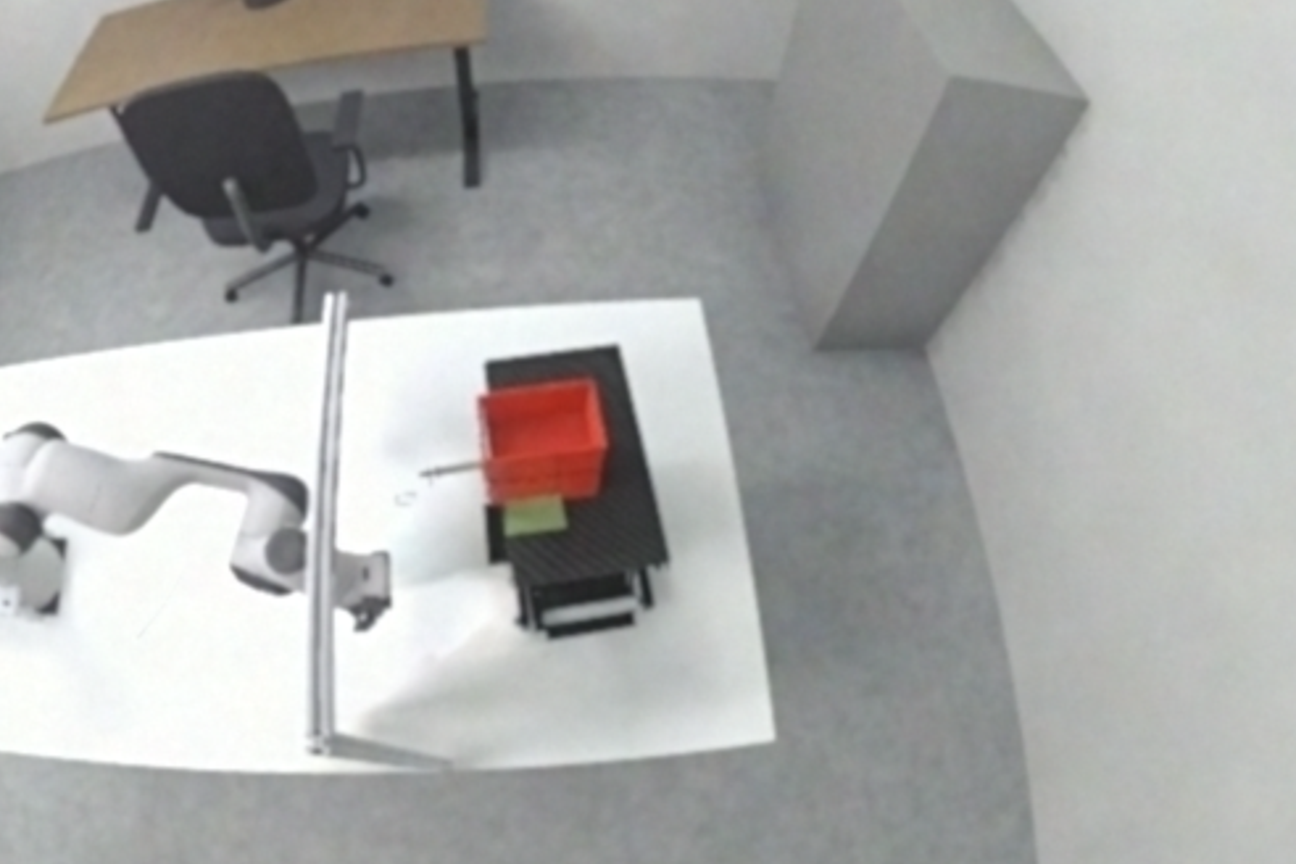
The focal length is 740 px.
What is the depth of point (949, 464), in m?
2.239
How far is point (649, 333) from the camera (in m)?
1.560
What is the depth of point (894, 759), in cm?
186.3
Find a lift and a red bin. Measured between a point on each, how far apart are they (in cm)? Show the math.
Lift: at (596, 549), depth ≈ 107.3 cm
Red bin: at (541, 435), depth ≈ 106.3 cm
Difference across the image ≈ 18.2 cm
Depth difference = 107.3 - 106.3 = 1.0 cm
Total distance = √(difference across the image² + depth difference²) = √(18.2² + 1.0²) = 18.2 cm
